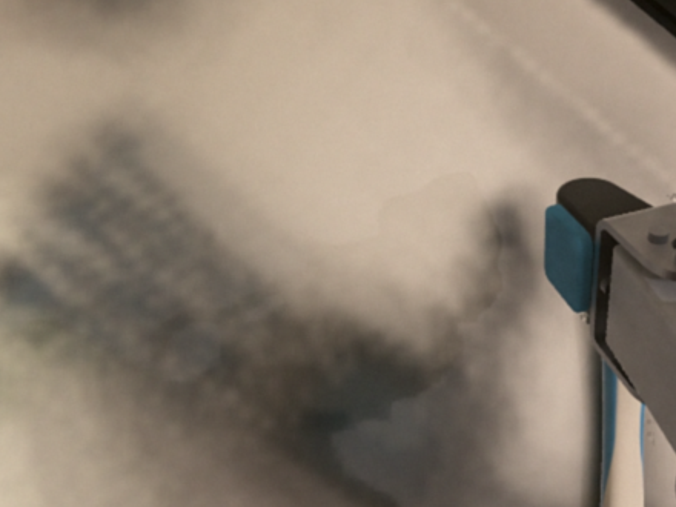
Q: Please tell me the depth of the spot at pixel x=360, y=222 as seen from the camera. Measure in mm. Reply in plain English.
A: The depth is 199 millimetres.
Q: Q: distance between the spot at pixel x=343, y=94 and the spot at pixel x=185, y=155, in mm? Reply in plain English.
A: About 53 millimetres, straight-line.
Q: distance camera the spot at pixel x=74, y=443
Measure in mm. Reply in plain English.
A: The depth is 209 millimetres.
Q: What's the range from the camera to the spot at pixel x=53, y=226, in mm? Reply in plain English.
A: Approximately 205 millimetres.
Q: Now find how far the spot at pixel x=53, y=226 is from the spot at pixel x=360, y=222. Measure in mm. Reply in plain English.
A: The distance is about 95 millimetres.
